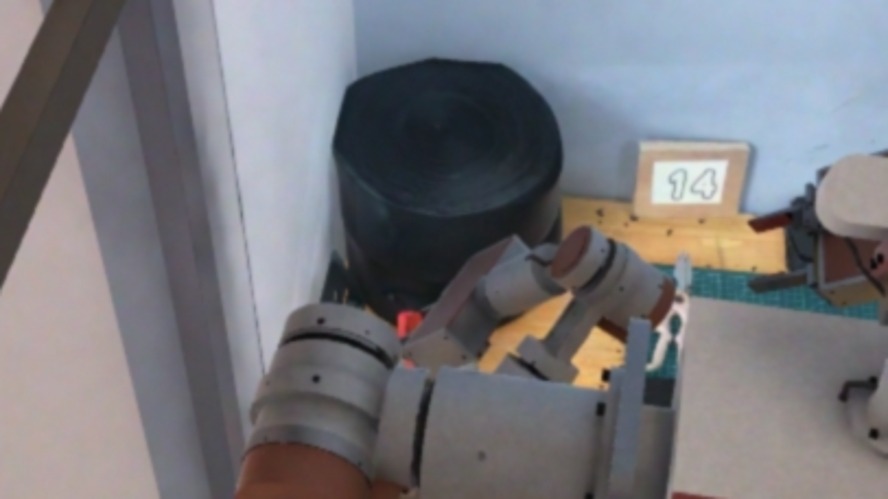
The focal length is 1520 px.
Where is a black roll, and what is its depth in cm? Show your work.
Pixel: (486, 134)
Opposite edges: (339, 184), (564, 151)
Apparent size = √((564 − 339)² + (184 − 151)²) = 227 px
Physical size ≈ 26.5 cm
Depth = focal length × physical size / apparent size = 1520 × 26.5 / 227 = 177.4 cm
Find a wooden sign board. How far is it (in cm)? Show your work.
Pixel: (676, 165)
Opposite edges: (634, 179), (743, 183)
Apparent size = √((743 − 634)² + (183 − 179)²) = 109 px
Physical size ≈ 13.6 cm
Depth = focal length × physical size / apparent size = 1520 × 13.6 / 109 = 189.7 cm
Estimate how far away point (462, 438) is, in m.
1.059
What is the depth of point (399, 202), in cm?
171.4
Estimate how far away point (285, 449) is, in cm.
106.3
